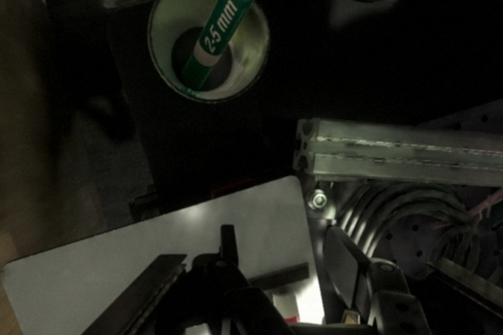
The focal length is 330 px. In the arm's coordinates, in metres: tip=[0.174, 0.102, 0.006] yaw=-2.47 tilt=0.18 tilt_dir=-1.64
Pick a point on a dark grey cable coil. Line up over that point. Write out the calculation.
Dark grey cable coil: at (466, 240)
Spot straight below the gripper: (251, 209)
Offset right in the image ≈ 0.182 m
Offset up in the image ≈ -0.028 m
Image right, in the arm's axes = (cos(yaw), sin(yaw)) = (cos(-2.47), sin(-2.47)) = (-0.783, -0.622)
Image up, in the arm's axes = (-sin(yaw), cos(yaw)) = (0.622, -0.783)
Move = offset right × image right + offset up × image up = 0.182 × (-0.783, -0.622) + (-0.028) × (0.622, -0.783) = (-0.160, -0.091) m
New position = tip + move = (0.174, 0.102) + (-0.160, -0.091) = (0.014, 0.011) m
Length of the move = √((-0.160)² + (-0.091)²) = 0.184 m
Lined up already (within 0.02 m)? 0.184 ≥ 0.02, so no
